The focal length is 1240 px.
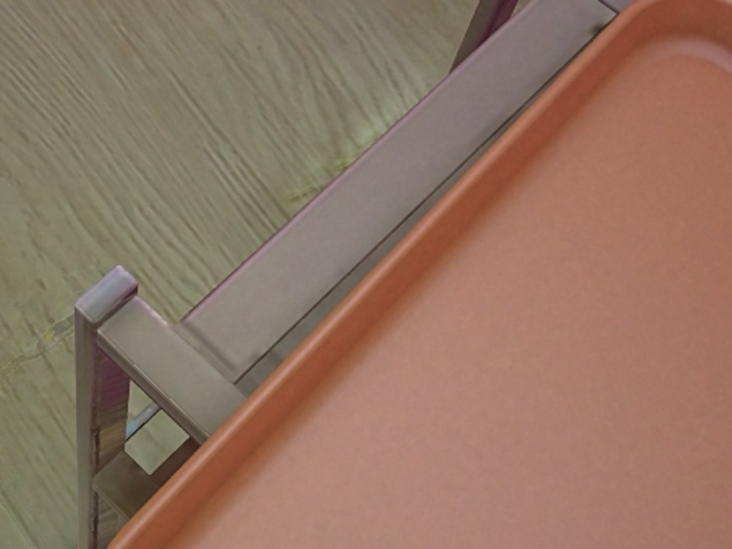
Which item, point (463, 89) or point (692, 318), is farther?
point (463, 89)

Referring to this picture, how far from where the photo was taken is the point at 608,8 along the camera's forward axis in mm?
438

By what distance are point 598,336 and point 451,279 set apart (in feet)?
0.15

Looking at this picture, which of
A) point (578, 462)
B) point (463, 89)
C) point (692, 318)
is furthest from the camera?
point (463, 89)

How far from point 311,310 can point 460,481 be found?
0.07 m

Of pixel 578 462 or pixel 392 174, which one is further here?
pixel 392 174

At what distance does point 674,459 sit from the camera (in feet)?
1.20

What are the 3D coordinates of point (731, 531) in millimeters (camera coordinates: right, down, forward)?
(100, 71, 360)

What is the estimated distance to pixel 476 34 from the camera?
48.9 cm

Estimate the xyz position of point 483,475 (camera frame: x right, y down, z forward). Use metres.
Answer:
(0.032, 0.056, 0.354)

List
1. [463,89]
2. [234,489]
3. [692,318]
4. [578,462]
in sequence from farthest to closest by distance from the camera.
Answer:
[463,89]
[692,318]
[578,462]
[234,489]

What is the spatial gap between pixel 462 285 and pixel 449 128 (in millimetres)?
58

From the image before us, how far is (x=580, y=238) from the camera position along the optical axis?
1.285 ft

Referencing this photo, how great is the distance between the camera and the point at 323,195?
1.271ft

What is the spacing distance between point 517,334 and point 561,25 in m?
0.12

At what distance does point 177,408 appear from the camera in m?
0.35

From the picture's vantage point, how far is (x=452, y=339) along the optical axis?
1.214ft

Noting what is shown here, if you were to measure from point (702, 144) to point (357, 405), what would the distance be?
148 millimetres

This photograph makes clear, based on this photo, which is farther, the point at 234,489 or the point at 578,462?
the point at 578,462

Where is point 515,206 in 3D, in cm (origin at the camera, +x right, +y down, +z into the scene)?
(4.6, -2.1, 39.3)

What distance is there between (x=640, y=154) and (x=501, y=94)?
0.05m

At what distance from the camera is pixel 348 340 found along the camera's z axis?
14.08 inches

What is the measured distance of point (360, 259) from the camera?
1.247 feet
